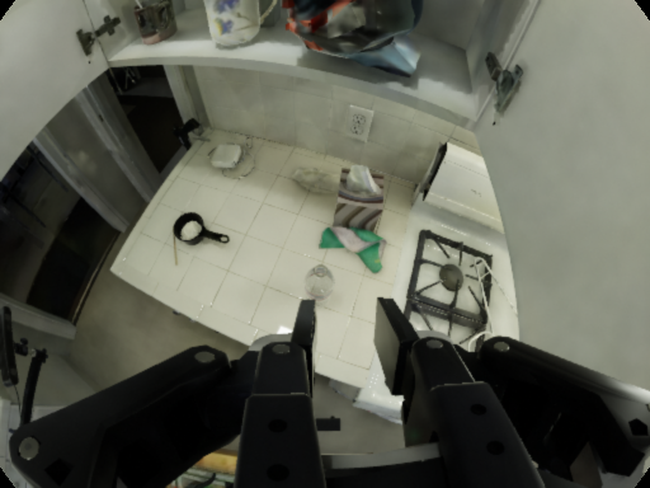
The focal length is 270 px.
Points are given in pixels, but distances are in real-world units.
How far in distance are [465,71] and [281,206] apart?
1.903ft

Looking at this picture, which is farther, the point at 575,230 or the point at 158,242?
the point at 158,242

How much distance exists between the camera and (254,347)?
74 millimetres

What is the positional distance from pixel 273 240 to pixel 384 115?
44.8 centimetres

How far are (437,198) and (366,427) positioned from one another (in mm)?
1295

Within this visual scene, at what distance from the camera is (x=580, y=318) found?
4.99 inches

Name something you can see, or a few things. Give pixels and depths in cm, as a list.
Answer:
- clear plastic water bottle [314,289]: 50.9 cm
- brown mug [154,27]: 32.8 cm
- crumpled tissue [326,186]: 79.5 cm
- green cloth [356,240]: 70.5 cm
- grate [422,237]: 76.0 cm
- striped tissue box [354,205]: 62.9 cm

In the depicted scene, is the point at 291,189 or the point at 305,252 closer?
the point at 305,252

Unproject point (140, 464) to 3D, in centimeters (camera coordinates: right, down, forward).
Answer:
(-4.2, 5.1, 3.7)

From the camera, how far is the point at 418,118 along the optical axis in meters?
0.622

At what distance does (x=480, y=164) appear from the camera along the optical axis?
1.838 feet

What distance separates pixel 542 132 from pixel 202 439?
29.9 cm

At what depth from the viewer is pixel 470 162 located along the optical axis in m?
0.564

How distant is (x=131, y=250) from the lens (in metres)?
0.674

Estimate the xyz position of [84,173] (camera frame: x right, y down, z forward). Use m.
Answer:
(-1.459, -0.427, 1.150)

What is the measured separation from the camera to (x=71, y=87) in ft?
0.998

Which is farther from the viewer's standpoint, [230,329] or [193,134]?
[193,134]

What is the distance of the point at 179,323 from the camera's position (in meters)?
1.449
